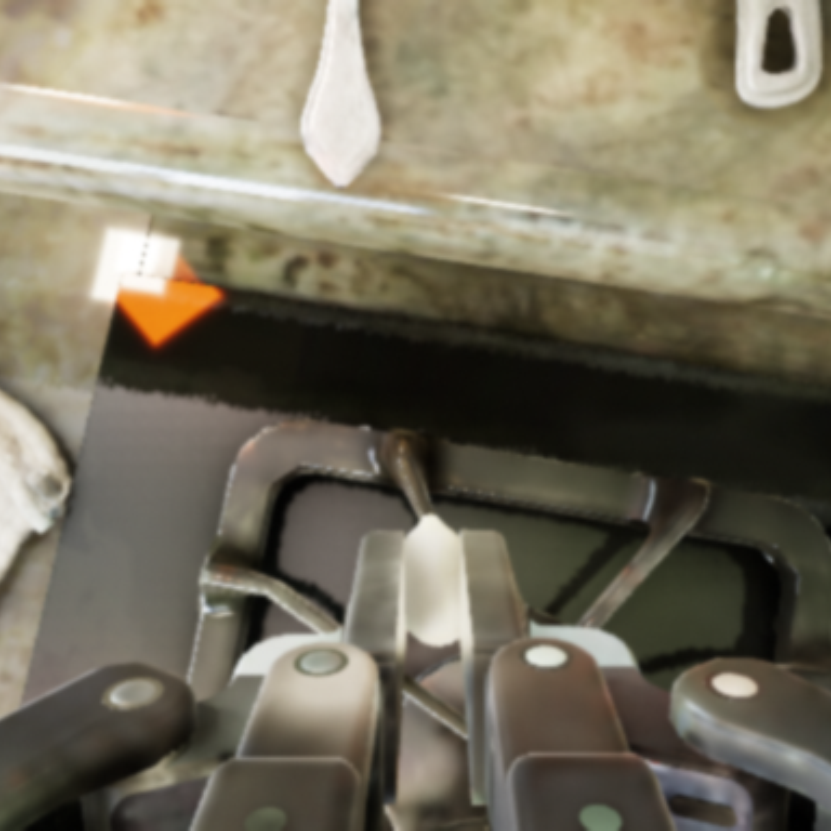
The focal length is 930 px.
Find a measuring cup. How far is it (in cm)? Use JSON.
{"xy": [801, 70], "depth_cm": 21.1}
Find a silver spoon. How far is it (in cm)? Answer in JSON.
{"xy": [330, 117], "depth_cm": 21.0}
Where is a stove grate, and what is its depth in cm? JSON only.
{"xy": [669, 520], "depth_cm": 31.3}
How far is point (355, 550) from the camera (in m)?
0.359
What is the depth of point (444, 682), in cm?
32.4
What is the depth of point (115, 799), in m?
0.088
